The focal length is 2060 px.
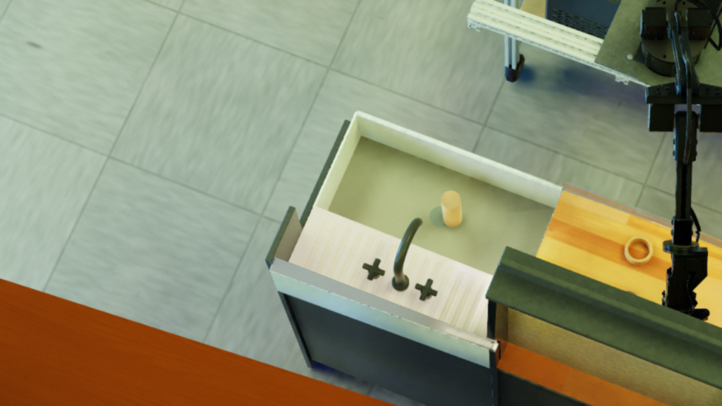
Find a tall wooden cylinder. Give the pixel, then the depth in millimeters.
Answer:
(451, 216), 3117 millimeters

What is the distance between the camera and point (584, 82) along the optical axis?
3.708m

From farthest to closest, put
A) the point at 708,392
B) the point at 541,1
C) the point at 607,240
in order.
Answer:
the point at 541,1 → the point at 607,240 → the point at 708,392

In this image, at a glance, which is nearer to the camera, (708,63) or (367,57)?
(708,63)

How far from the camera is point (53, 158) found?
3735 millimetres

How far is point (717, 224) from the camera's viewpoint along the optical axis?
3.605 metres

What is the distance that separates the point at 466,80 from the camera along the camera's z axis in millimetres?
3726

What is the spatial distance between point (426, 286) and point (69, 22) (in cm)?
112.0

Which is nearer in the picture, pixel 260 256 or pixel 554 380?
pixel 554 380

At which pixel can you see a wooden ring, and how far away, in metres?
[635,238], 3.031 metres

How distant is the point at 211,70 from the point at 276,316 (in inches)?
19.17

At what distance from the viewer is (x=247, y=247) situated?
365.5 centimetres

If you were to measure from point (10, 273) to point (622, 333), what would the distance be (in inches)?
55.85

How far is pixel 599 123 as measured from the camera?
368.1 centimetres

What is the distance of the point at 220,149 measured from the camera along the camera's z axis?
3718mm

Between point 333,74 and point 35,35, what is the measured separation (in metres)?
0.563

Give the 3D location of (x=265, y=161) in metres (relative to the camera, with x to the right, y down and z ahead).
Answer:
(-0.172, -0.074, 3.704)

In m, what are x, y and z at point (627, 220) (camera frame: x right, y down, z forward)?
(0.395, 0.027, 3.057)

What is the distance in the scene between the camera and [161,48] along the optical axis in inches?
149.18
